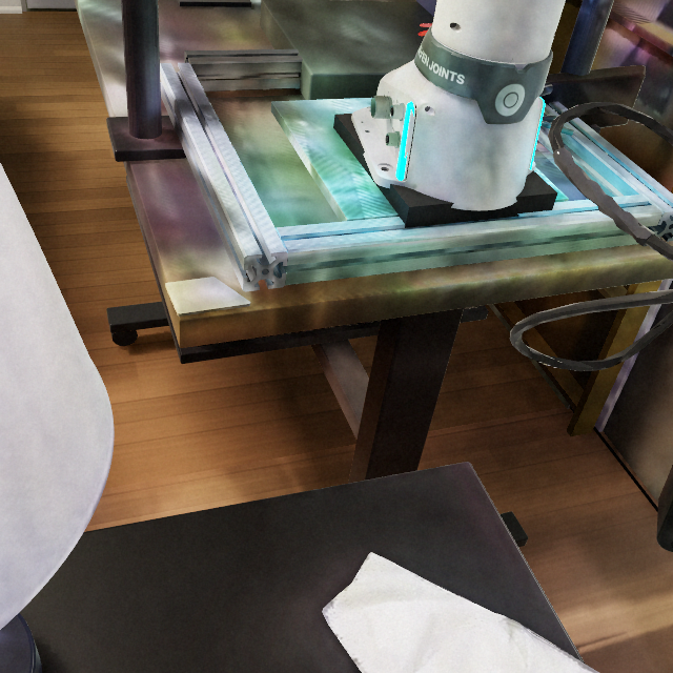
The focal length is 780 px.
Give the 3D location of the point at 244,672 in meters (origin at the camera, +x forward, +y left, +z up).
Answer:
(0.495, 0.058, -0.214)

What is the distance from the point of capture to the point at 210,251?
0.77 m

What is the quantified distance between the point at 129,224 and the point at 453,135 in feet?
4.89

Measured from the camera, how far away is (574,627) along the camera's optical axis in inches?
50.89

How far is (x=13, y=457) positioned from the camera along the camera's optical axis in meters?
0.25

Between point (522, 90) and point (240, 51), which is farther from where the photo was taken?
point (240, 51)

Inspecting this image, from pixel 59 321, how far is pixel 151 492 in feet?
3.88

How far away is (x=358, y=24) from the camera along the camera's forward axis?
1164mm

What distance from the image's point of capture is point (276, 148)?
936 millimetres

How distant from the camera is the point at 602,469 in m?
1.57

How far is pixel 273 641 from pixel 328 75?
730 mm

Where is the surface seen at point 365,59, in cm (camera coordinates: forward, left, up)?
(105.7, -3.9, 37.6)

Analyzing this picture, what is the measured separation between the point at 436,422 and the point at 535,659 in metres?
1.12

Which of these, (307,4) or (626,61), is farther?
(626,61)

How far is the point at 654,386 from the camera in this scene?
1488 mm

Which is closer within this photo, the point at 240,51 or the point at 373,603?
the point at 373,603

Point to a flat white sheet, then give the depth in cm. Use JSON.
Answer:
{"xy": [211, 287], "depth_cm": 71.6}

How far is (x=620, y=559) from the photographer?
140.8 centimetres
